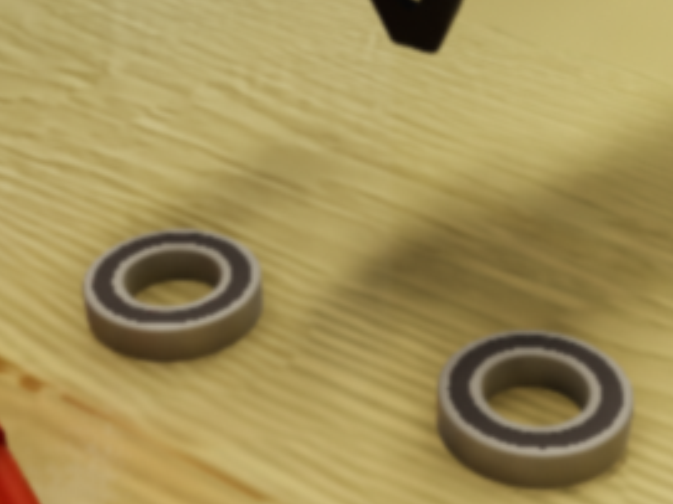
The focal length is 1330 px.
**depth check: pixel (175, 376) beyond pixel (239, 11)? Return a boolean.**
false

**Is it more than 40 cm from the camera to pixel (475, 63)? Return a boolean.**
true

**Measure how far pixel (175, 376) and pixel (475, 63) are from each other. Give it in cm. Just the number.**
23.1

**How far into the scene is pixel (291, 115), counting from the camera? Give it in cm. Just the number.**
52.8

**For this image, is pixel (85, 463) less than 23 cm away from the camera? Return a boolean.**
false

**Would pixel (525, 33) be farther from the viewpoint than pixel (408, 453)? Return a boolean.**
true

